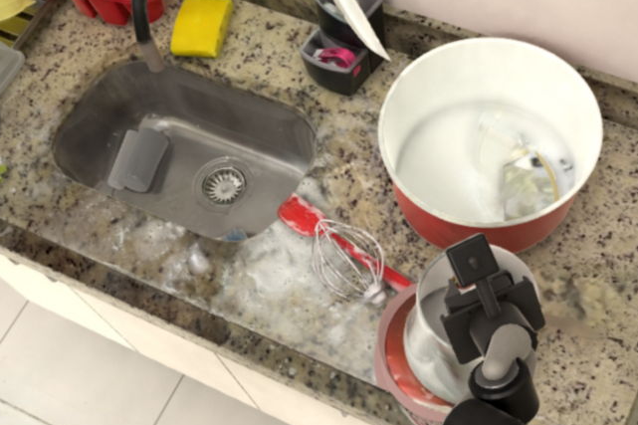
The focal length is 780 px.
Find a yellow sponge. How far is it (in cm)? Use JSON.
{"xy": [210, 30], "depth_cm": 132.6}
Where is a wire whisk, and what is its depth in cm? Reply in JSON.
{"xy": [371, 294], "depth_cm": 110.5}
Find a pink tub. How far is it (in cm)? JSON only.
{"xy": [426, 399], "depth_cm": 98.9}
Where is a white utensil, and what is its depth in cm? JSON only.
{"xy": [373, 44], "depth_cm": 118.4}
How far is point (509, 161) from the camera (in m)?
1.207
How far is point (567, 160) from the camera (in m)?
1.194
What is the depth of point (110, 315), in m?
1.658
